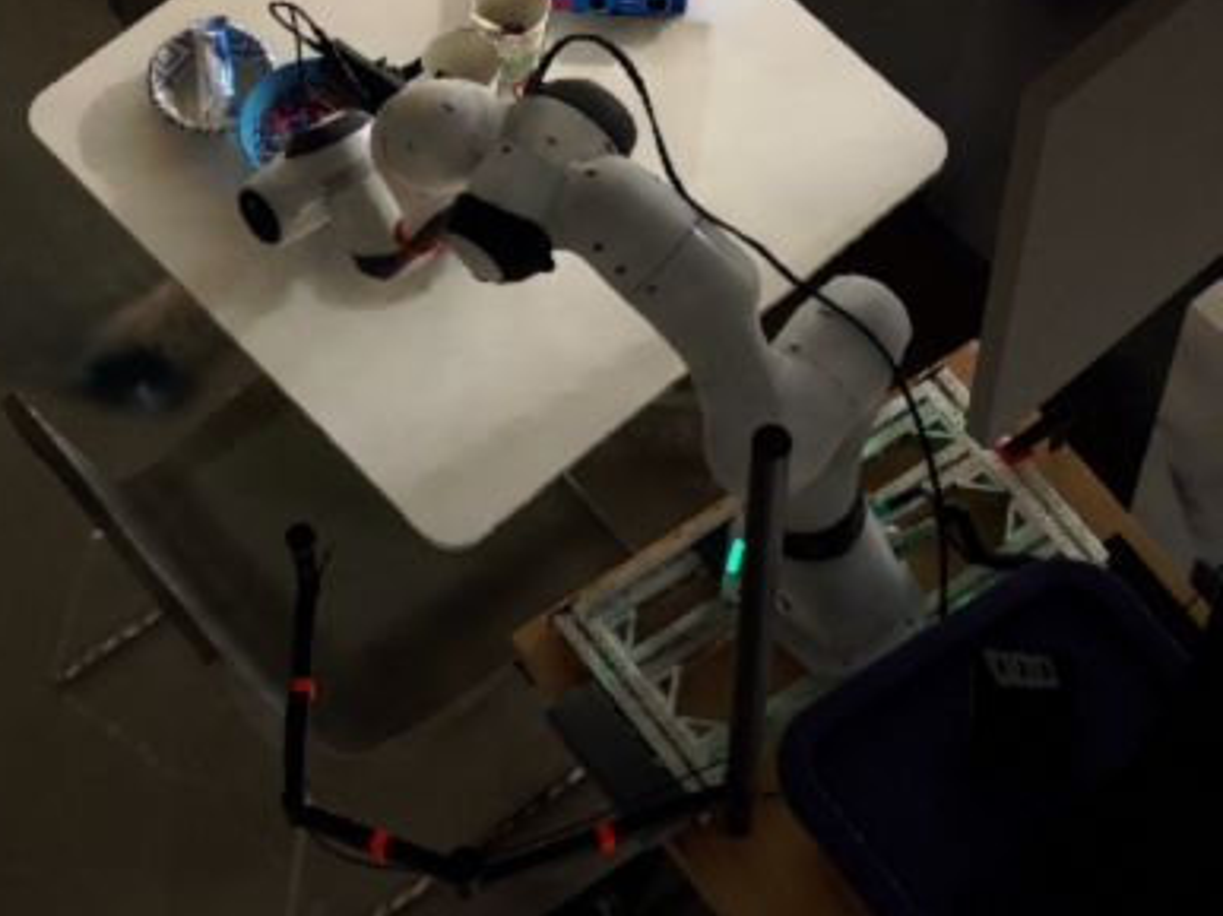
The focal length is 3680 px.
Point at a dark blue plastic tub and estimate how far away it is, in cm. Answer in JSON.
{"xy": [869, 797], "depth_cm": 348.0}
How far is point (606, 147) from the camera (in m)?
3.51
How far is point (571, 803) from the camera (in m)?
4.60
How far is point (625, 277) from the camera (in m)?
3.43
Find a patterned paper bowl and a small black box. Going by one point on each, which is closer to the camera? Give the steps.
Patterned paper bowl: at (169, 58), depth ≈ 420.9 cm
Small black box: at (1012, 692), depth ≈ 347.9 cm
Compare the depths: 347.9 < 420.9
Closer: small black box
